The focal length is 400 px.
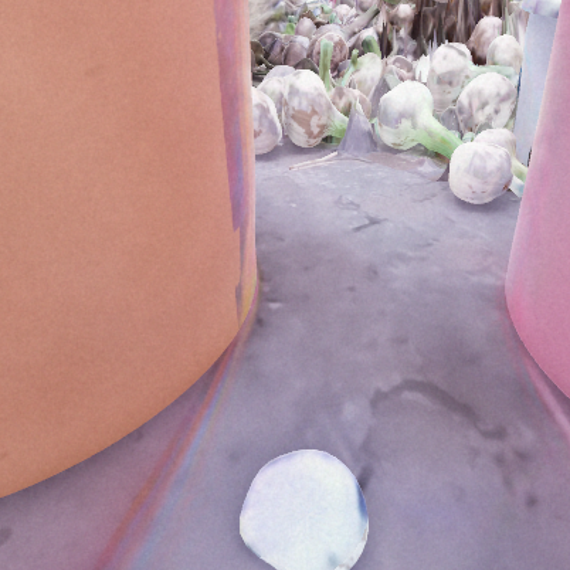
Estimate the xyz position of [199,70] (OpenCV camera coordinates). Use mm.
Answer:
(-25, -63, 126)

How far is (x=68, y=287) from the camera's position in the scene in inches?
4.49

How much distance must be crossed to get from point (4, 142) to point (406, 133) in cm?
37.7

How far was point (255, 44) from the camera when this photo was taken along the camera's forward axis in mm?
792

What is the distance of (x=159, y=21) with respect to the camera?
108 millimetres

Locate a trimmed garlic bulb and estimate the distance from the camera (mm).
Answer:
(484, 177), 291 mm

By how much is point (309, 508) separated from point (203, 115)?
0.129 m

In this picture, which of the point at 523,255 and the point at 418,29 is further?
the point at 418,29

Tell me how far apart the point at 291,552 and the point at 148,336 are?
84 mm

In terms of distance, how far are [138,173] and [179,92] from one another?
0.026 m

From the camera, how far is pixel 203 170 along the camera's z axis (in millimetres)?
139

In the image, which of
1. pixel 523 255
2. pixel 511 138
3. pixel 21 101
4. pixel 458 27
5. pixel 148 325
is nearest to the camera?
pixel 21 101

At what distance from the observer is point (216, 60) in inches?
5.22

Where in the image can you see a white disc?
(308,529)

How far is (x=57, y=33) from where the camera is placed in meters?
0.090

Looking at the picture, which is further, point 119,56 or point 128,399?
point 128,399

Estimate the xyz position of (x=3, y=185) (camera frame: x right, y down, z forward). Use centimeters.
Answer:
(-6.1, -2.1, 9.4)

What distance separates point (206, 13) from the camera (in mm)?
123

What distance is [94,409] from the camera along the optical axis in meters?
0.141
